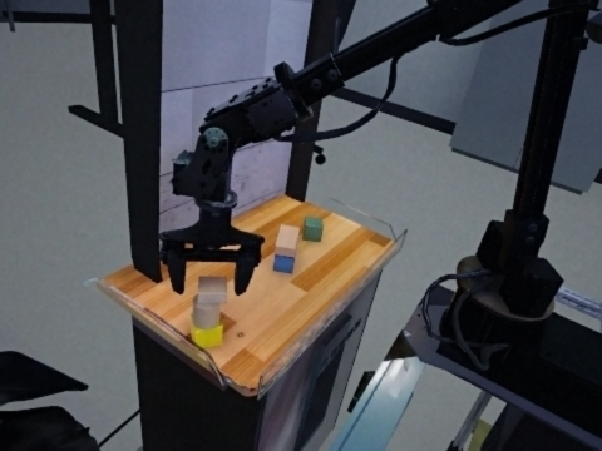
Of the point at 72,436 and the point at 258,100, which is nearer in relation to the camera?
the point at 258,100

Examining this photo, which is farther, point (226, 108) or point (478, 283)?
point (478, 283)

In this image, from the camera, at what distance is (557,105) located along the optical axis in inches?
13.37

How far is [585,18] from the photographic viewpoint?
302 mm

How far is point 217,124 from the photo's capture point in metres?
0.351

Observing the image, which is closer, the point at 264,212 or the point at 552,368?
the point at 552,368

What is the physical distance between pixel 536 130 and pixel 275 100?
22.0 centimetres

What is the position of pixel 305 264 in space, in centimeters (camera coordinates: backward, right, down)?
(-63.9, 0.6, 6.0)

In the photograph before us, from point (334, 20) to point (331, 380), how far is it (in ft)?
1.927

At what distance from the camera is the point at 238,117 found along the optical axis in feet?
1.138

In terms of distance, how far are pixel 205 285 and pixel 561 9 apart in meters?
0.389

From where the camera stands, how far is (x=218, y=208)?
0.389 metres

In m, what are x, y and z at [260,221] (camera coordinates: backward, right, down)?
(-0.728, -0.070, -0.007)

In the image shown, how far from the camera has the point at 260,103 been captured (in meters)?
0.322

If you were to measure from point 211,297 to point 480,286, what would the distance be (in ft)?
0.907

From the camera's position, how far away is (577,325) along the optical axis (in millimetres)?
458

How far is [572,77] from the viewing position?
323 mm
